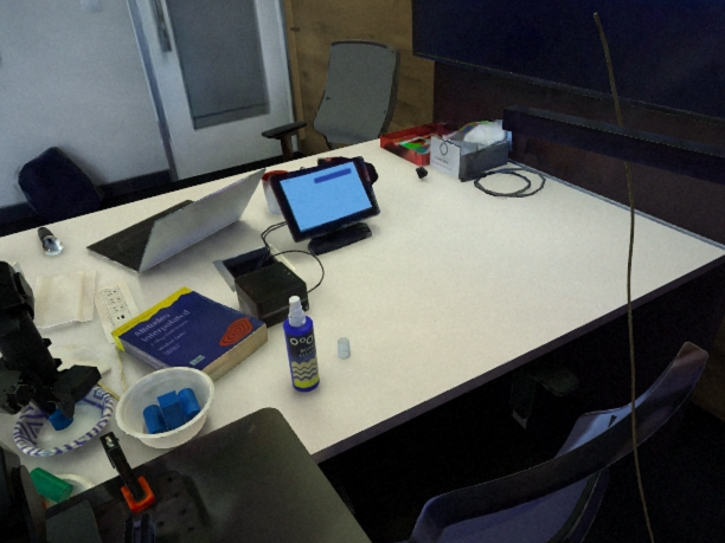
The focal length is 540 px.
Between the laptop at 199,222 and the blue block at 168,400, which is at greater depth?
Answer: the laptop
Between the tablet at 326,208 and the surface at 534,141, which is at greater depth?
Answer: the surface at 534,141
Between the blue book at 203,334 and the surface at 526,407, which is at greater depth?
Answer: the surface at 526,407
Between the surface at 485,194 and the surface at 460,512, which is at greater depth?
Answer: the surface at 485,194
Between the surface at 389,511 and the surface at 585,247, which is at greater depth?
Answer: the surface at 585,247
